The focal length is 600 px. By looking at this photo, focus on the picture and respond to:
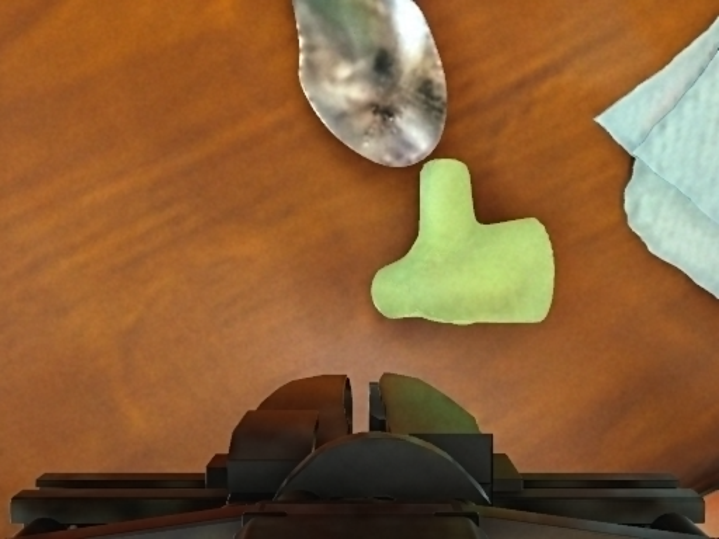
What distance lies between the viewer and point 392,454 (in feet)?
0.26

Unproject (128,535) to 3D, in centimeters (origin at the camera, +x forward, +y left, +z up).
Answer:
(6.9, 2.6, -3.0)

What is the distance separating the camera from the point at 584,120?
144mm

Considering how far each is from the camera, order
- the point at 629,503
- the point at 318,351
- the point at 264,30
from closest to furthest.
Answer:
the point at 629,503 → the point at 264,30 → the point at 318,351

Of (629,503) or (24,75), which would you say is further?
(24,75)

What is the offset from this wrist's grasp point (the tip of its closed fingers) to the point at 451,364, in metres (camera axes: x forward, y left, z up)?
(0.027, -0.024, 0.009)

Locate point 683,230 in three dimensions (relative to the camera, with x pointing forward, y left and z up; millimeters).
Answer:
(148, -80, 9)

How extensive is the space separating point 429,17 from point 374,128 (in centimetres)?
2.8

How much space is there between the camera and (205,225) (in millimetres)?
153

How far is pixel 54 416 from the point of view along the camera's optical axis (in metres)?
0.17

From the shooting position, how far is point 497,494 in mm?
88

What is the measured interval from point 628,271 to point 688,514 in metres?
0.08

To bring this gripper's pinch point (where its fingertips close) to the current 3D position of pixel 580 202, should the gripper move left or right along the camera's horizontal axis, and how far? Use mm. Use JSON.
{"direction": "right", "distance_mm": 55}

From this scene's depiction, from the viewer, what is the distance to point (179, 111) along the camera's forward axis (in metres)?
0.14

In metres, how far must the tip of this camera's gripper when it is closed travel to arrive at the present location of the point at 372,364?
0.03

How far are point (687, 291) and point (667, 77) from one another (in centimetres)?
5.4

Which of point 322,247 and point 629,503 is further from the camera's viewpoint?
point 322,247

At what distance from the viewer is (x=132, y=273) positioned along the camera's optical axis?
15.6 cm

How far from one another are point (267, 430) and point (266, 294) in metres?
0.07

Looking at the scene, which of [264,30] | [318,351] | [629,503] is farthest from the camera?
[318,351]

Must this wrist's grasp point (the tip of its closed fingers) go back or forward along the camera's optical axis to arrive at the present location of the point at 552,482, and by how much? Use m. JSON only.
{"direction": "back", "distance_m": 0.041}

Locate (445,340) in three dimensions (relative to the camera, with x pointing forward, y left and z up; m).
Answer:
(0.160, -0.023, -0.019)

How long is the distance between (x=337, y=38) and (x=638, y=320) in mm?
104

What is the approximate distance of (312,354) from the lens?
16.1 centimetres

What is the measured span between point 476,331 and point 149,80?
103mm

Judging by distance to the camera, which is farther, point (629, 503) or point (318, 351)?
point (318, 351)

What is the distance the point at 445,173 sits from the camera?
137 mm
